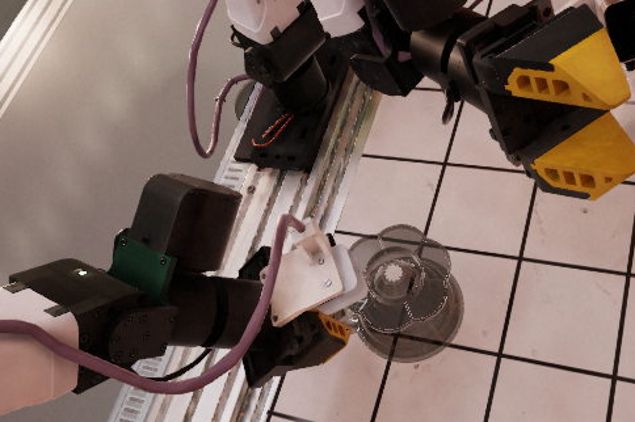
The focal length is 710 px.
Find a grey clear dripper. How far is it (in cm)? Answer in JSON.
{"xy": [386, 320], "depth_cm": 59.1}
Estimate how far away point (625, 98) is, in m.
0.352
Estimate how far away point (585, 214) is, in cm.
69.5
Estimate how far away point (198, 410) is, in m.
0.694
